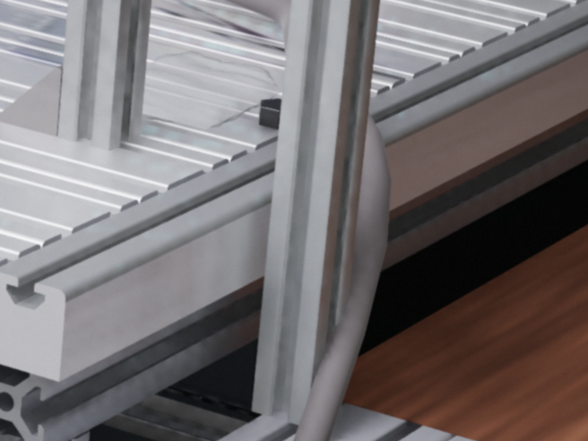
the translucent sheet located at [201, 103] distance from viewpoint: 1.71 m
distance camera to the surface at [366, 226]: 1.65 m
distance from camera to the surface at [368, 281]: 1.64 m
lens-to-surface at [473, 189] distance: 1.87 m
